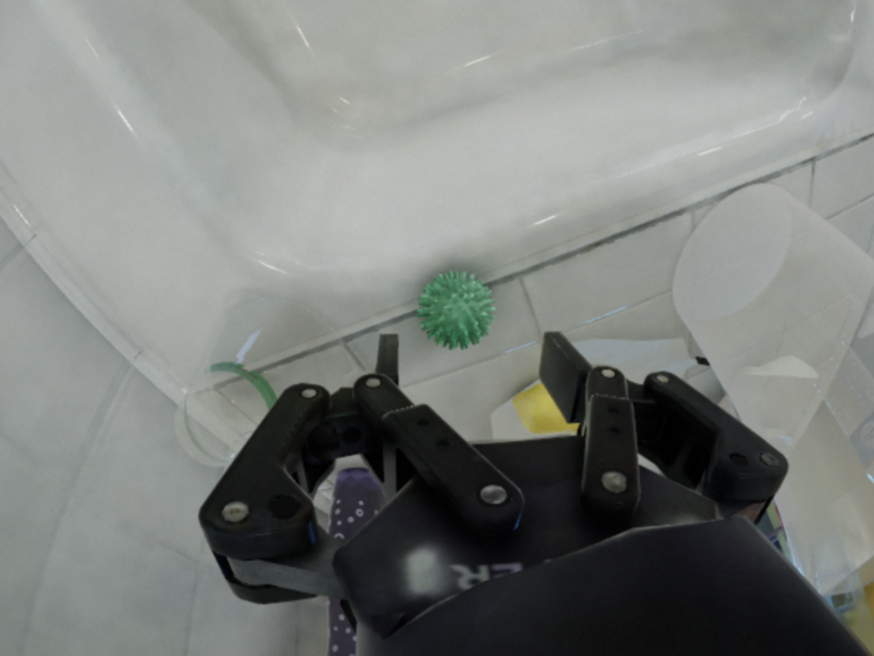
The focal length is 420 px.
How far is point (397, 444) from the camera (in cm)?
9.3
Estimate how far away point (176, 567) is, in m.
0.207
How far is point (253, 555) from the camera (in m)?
0.067
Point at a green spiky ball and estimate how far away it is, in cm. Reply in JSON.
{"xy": [442, 308], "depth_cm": 20.2}
